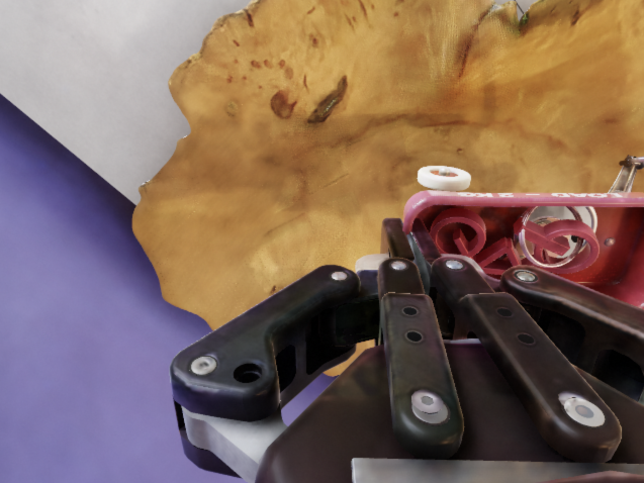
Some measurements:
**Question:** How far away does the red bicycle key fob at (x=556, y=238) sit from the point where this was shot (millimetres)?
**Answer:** 158

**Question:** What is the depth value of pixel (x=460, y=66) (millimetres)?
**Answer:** 196

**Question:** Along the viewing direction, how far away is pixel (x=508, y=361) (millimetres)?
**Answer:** 85

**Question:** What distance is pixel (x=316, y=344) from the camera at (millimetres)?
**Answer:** 129

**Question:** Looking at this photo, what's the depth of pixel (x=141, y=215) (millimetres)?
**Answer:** 210

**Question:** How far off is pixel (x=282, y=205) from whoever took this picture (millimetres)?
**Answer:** 234

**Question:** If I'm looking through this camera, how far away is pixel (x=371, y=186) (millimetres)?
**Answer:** 240

